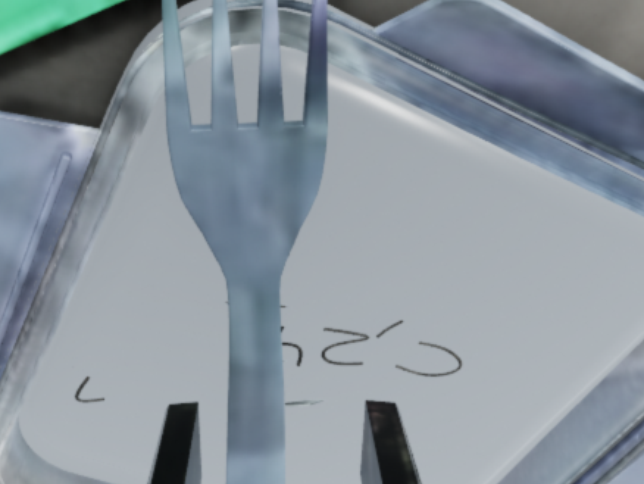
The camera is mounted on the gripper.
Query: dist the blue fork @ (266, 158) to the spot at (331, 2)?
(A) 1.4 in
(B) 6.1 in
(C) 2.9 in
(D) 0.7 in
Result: (A) 1.4 in
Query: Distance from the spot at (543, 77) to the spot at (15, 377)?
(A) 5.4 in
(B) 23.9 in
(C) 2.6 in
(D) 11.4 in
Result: (A) 5.4 in
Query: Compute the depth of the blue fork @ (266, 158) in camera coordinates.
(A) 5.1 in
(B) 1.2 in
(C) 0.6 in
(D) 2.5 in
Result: (A) 5.1 in
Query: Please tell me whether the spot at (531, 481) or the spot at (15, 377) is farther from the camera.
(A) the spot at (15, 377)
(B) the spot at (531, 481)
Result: (B) the spot at (531, 481)
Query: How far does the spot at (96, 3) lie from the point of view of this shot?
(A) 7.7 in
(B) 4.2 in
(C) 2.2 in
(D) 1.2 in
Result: (B) 4.2 in
